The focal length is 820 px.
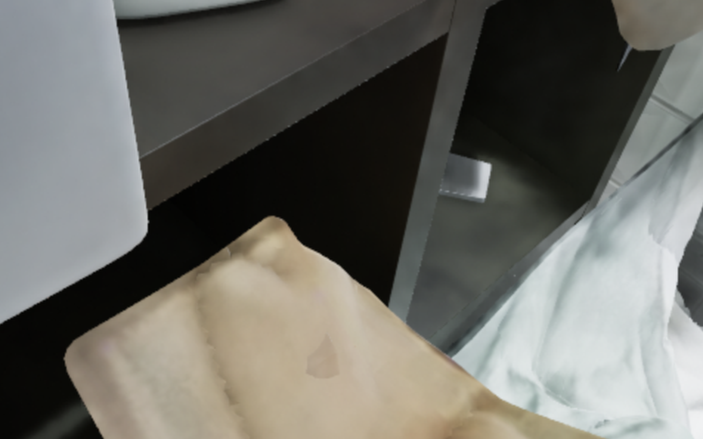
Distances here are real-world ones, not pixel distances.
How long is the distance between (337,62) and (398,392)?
131 millimetres

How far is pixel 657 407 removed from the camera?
525 mm

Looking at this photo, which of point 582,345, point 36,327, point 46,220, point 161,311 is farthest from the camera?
point 582,345

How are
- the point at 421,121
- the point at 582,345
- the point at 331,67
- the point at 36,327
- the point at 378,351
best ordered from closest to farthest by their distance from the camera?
the point at 331,67, the point at 421,121, the point at 378,351, the point at 36,327, the point at 582,345

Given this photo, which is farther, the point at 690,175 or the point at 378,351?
the point at 690,175

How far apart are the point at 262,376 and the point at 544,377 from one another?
28.6cm

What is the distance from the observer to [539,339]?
0.483 m

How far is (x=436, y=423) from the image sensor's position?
295 mm

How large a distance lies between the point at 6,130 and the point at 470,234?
41.8 centimetres

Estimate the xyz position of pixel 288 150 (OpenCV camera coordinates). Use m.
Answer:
(-0.029, -0.032, 0.374)

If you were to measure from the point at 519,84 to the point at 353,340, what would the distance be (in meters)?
0.299

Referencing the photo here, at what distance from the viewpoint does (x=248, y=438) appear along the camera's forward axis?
0.257m

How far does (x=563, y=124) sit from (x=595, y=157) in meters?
0.030

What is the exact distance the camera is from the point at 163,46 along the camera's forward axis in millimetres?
215

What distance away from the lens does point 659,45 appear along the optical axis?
10.98 inches

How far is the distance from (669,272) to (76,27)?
45.6 cm

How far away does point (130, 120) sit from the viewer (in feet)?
0.483

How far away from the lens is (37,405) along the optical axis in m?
0.424

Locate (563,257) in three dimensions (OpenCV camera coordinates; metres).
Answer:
(0.120, 0.022, 0.466)

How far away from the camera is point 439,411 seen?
30.0 cm

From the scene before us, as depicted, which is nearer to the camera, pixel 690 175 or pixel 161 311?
pixel 161 311

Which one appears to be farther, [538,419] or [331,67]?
[538,419]

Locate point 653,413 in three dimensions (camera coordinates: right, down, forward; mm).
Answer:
(189, 121, 516)
